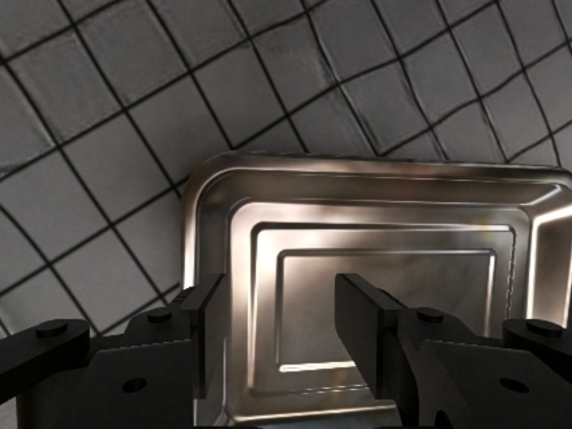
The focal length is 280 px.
Query: If you stretched a string from pixel (286,243) straight to pixel (347,373), how long would it be in cm? No need to be exact.
Result: ~9 cm
Query: Which is at a greater distance from the camera, pixel (312,156) or pixel (347,373)?
Result: Pixel (347,373)
Query: Which is at a greater distance from the camera, pixel (398,390) or pixel (286,243)?
Result: Pixel (286,243)
Query: How far from the camera would you say pixel (273,424) is in cm? No need to be exact.
Result: ~17 cm
